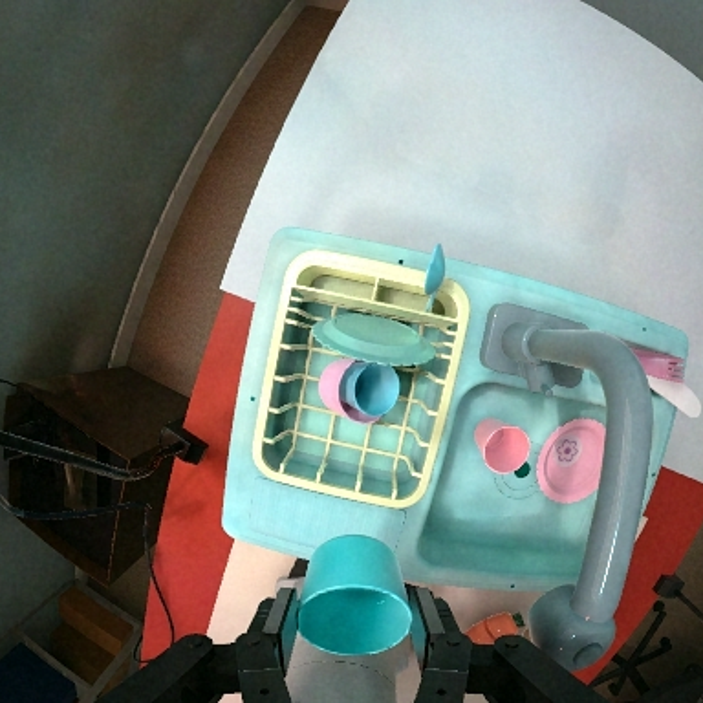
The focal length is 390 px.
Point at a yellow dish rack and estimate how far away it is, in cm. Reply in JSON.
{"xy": [396, 299], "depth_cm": 31.3}
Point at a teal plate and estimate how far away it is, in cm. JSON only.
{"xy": [352, 334], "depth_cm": 25.9}
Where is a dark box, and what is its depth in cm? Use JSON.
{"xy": [90, 443], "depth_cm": 69.8}
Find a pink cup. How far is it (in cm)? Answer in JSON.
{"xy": [504, 456], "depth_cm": 32.0}
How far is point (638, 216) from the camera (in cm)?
36.5
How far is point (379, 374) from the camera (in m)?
0.29
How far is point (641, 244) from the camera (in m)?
0.37
